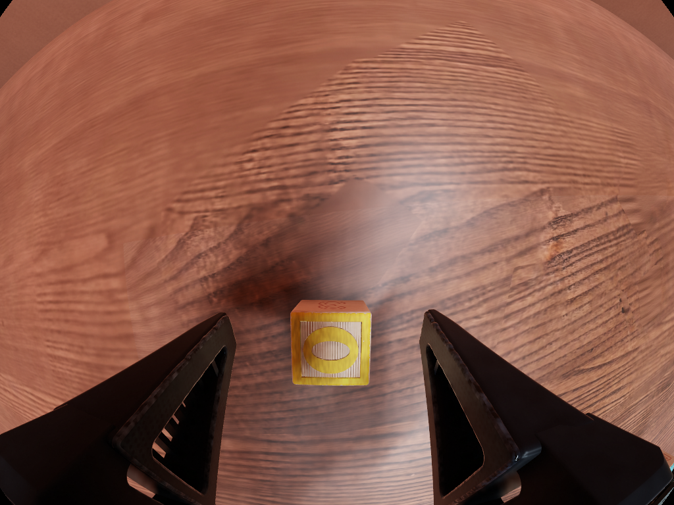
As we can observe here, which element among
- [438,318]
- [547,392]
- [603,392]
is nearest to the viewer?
[547,392]

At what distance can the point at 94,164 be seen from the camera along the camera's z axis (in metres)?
0.134

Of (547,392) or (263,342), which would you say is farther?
(263,342)

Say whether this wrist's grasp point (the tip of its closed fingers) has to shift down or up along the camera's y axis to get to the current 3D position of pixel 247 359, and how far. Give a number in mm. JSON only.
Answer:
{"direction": "down", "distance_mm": 26}

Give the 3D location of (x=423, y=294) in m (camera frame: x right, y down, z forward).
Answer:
(0.042, 0.021, 0.132)

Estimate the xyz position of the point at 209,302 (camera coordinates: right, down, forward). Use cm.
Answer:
(-6.4, 2.5, 13.2)

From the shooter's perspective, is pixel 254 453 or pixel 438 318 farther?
pixel 254 453

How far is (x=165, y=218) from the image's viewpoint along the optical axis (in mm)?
133

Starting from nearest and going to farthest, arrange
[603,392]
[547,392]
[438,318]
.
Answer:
[547,392]
[438,318]
[603,392]

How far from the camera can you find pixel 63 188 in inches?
5.28

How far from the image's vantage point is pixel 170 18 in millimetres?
138

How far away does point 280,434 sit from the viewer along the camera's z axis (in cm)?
12.9

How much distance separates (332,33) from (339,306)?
157 mm

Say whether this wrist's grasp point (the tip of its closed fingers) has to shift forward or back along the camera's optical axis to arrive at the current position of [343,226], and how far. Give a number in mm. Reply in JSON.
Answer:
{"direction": "forward", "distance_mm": 45}

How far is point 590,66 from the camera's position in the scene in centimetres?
13.7

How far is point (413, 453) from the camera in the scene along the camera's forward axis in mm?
129

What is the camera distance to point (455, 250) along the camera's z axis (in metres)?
0.132

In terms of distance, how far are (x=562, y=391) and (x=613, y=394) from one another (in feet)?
0.254

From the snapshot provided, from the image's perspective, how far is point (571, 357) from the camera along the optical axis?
0.130m

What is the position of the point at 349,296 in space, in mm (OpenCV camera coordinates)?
(6, 21, 132)

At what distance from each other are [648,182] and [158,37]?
41.7 cm

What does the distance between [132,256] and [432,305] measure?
0.165 meters

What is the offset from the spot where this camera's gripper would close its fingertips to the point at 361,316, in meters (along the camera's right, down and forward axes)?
(0.012, -0.004, 0.012)

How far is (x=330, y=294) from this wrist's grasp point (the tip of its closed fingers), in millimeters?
44

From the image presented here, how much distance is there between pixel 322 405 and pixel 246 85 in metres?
0.178

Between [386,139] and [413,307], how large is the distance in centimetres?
8.5
